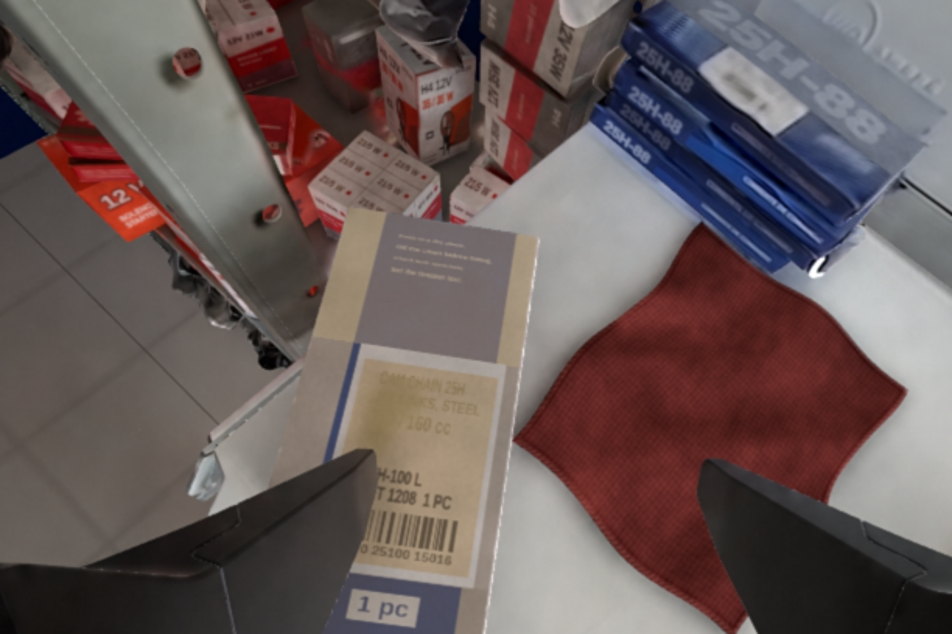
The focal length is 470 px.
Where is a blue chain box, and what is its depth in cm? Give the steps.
Pixel: (766, 92)
Endpoints: (658, 3), (883, 188)
Apparent size = sqrt((883 - 658)**2 + (188 - 3)**2) = 291 px
True size ~ 12.9 cm
Distance from the camera = focal length * true size / apparent size = 470 * 12.9 / 291 = 20.8 cm
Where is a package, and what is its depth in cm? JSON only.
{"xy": [413, 19], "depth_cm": 30.9}
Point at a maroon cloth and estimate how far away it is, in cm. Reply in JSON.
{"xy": [766, 401], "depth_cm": 21.1}
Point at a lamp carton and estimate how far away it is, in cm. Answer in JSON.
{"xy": [515, 145], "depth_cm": 36.3}
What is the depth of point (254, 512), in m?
0.072
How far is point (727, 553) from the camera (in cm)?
9.7
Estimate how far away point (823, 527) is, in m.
0.074
